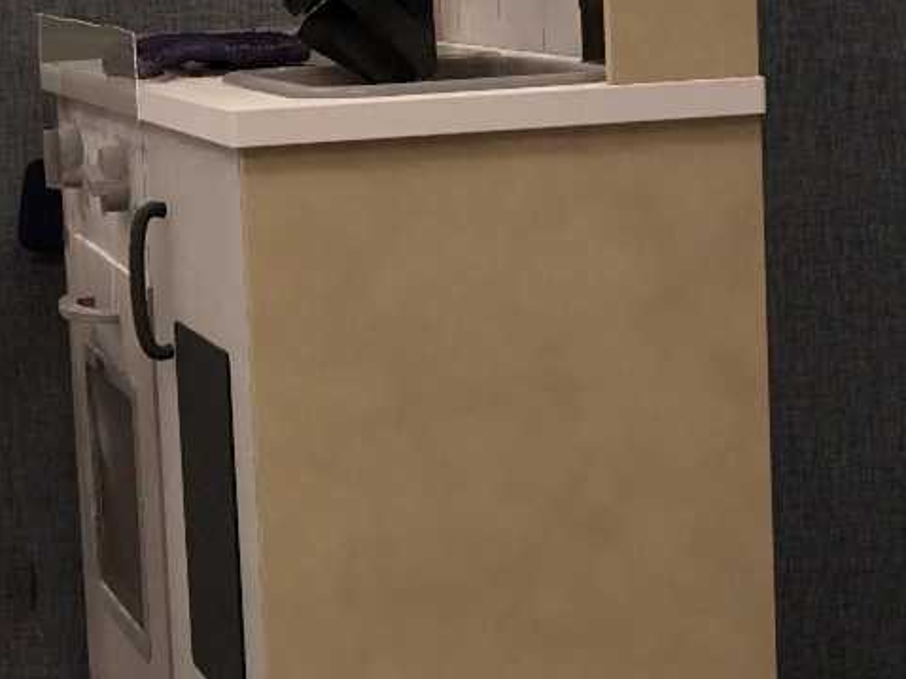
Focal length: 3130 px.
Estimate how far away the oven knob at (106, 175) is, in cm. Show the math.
Actual span ≈ 3.9 cm
Edge pixels: (102, 147), (111, 211)
Span in the image = √((111 − 102)² + (211 − 147)²) = 65 px
Depth = focal length × actual span ÷ span in the image = 3130 × 3.9 ÷ 65 = 187.8 cm
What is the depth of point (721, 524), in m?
1.637
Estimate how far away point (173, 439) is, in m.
1.819
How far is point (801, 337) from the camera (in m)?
2.417
